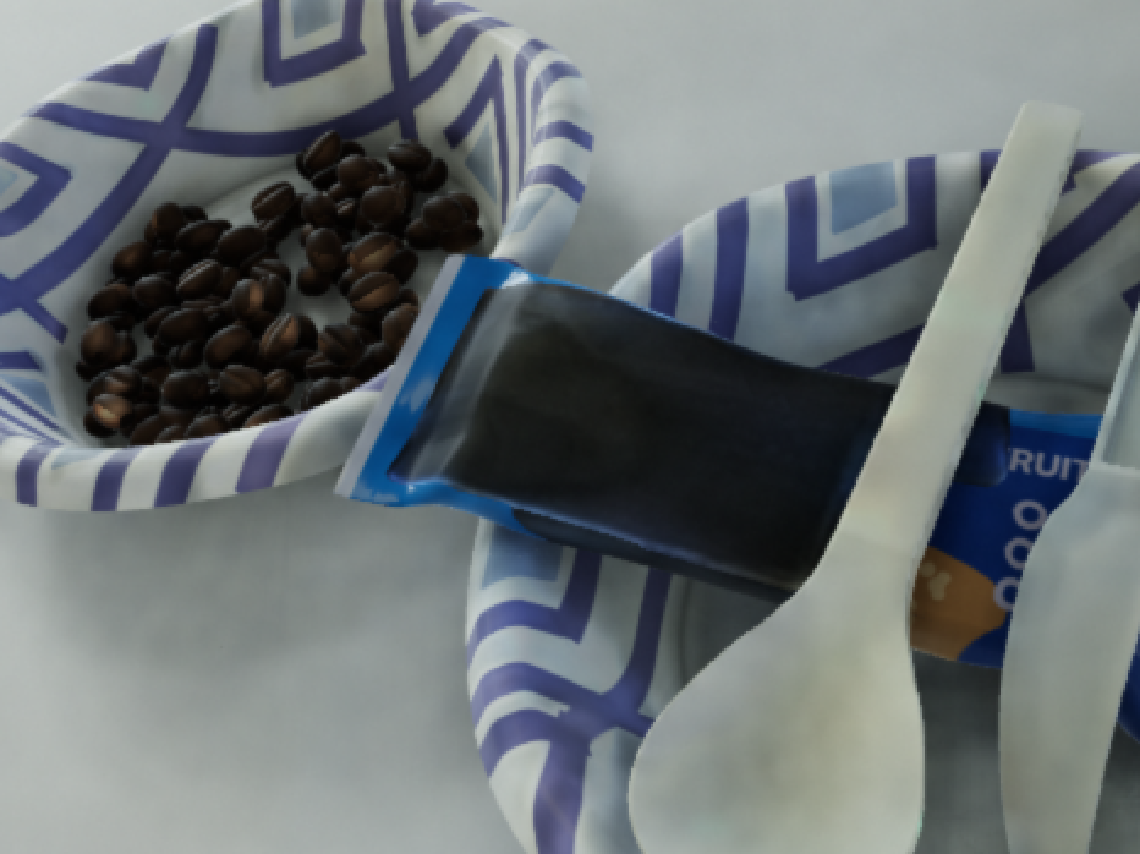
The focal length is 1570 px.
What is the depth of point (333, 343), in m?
0.31
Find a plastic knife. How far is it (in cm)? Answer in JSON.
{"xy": [1089, 573], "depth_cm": 21.2}
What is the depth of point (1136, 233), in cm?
24.8
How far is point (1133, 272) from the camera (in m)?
0.25
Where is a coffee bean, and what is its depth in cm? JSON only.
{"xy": [453, 233], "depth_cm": 32.9}
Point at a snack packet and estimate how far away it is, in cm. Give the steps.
Pixel: (607, 419)
Edge pixels: (581, 550), (655, 311)
Apparent size = sqrt((655 - 581)^2 + (550 - 311)^2) = 250 px
Physical size ≈ 4.0 cm
Distance from the camera = focal length * physical size / apparent size = 1570 * 4.0 / 250 = 25.1 cm
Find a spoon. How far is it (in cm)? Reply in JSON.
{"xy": [718, 813], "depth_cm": 20.3}
